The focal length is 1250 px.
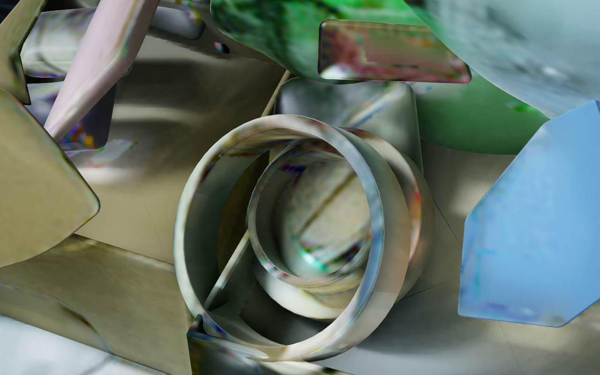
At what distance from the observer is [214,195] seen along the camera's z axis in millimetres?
422

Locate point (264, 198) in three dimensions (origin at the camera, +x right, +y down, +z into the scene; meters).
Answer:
(-0.012, 0.004, 0.424)

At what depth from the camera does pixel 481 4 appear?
377mm

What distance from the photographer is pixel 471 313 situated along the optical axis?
1.284 ft

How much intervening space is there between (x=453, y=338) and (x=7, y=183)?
16.1 cm

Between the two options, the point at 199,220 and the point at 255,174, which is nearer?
the point at 199,220

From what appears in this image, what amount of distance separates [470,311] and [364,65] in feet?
0.313

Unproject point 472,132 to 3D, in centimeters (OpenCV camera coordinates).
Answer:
(6.6, -2.1, 47.5)

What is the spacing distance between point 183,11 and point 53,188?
0.141 metres

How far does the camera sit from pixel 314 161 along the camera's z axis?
428 millimetres

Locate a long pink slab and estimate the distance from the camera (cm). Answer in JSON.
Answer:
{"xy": [119, 47], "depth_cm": 46.3}

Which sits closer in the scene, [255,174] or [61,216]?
[61,216]

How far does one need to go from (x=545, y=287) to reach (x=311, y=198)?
88 mm

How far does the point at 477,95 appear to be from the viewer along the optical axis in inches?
17.96

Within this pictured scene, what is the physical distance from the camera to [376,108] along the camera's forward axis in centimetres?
45.3

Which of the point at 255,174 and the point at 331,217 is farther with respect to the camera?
the point at 255,174

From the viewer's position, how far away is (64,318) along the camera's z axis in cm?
48.6

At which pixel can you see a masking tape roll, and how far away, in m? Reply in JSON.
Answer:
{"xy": [256, 139], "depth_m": 0.411}

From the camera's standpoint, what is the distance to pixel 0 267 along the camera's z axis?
0.426 meters
